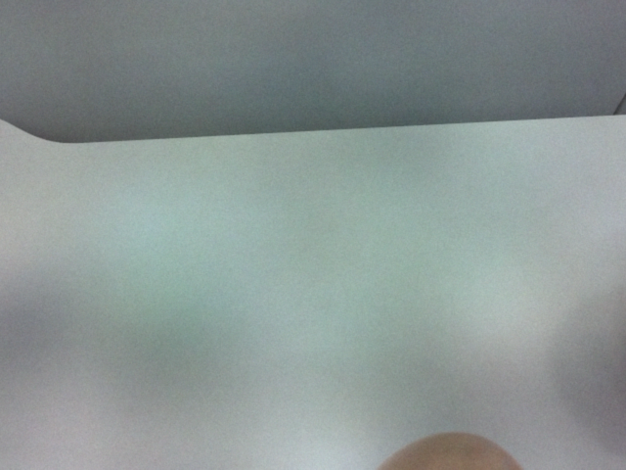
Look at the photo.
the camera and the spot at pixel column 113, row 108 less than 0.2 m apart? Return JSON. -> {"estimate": false}
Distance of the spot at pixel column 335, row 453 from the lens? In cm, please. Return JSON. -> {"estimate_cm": 26.0}
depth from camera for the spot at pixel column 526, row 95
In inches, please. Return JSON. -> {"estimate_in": 14.5}
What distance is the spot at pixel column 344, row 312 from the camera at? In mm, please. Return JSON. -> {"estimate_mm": 291}
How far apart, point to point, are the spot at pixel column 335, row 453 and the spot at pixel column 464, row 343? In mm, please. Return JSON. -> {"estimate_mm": 73}
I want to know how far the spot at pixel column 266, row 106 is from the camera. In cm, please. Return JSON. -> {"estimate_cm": 36.1}
